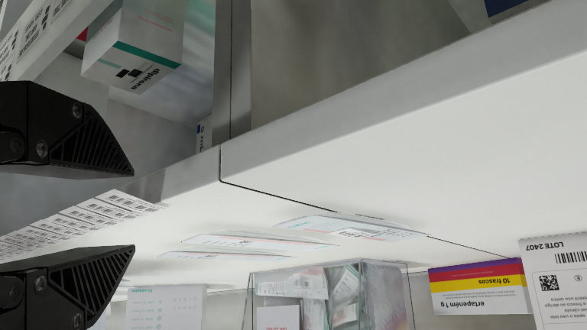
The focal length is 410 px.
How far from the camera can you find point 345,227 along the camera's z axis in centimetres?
26.0

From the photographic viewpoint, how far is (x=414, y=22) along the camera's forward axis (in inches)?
17.26

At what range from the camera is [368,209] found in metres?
0.254

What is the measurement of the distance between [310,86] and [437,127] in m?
0.114

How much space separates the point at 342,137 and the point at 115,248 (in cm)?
10.5

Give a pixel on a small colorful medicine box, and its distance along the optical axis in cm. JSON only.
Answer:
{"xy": [483, 290], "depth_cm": 57.5}

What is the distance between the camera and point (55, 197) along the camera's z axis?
689 millimetres

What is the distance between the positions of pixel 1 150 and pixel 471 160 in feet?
0.553

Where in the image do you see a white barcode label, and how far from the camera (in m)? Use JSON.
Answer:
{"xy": [351, 233], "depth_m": 0.271}

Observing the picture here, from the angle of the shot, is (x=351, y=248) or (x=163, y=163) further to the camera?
(x=163, y=163)

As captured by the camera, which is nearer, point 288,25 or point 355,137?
point 355,137

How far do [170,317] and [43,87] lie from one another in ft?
2.265

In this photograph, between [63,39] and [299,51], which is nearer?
[299,51]

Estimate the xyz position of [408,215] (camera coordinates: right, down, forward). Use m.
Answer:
(0.078, 0.034, 0.276)

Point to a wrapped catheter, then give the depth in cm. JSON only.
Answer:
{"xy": [406, 232], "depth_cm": 28.7}

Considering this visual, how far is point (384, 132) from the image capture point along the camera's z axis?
0.144m

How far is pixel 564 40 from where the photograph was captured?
0.106m

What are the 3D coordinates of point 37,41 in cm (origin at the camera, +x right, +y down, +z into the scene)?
(-32.6, -15.7, 51.6)

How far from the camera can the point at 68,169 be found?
14.5 cm

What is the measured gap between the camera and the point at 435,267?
2.113ft
